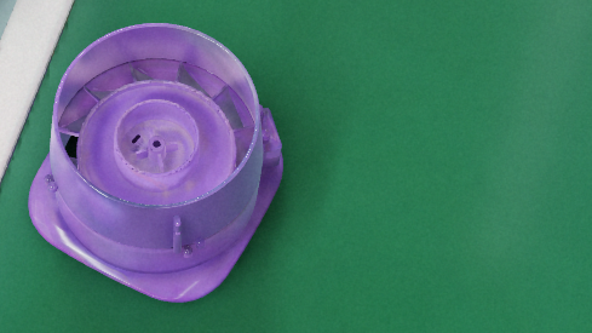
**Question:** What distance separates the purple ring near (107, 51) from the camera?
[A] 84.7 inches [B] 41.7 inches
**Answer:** B

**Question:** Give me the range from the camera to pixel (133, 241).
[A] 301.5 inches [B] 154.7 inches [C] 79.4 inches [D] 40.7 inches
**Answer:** D

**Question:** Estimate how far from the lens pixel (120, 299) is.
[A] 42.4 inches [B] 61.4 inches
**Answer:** A

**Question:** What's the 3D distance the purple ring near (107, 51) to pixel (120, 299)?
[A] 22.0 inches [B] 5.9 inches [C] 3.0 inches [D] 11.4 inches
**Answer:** B

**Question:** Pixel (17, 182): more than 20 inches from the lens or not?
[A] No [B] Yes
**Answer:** B

